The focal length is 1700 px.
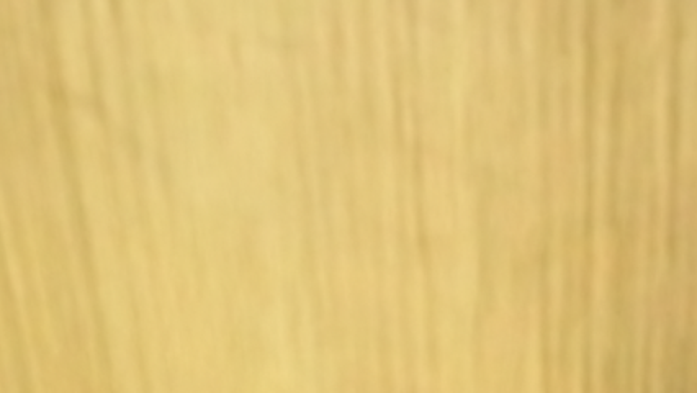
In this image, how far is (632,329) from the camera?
0.833 ft

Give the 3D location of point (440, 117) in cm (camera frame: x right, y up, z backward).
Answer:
(1.3, 1.1, -23.5)

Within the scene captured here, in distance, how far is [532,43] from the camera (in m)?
0.23

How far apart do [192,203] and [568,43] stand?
0.06 metres

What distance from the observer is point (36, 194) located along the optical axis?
23.8cm

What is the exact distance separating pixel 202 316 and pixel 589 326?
0.187ft

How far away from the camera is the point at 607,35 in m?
0.23

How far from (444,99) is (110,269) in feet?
0.18

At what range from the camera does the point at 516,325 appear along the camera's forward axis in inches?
9.95

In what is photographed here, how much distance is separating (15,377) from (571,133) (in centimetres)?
9.0

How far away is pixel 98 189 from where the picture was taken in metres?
0.24

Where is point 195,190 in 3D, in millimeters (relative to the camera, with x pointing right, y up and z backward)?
(-22, 1, -239)

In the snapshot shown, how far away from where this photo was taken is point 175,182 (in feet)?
0.78

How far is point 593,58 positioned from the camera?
0.23m

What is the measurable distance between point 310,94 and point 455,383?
53mm

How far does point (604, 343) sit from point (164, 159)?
0.234 ft

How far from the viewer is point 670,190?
24.2 cm

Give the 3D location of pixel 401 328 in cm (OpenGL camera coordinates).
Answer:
(0.8, -1.9, -25.2)
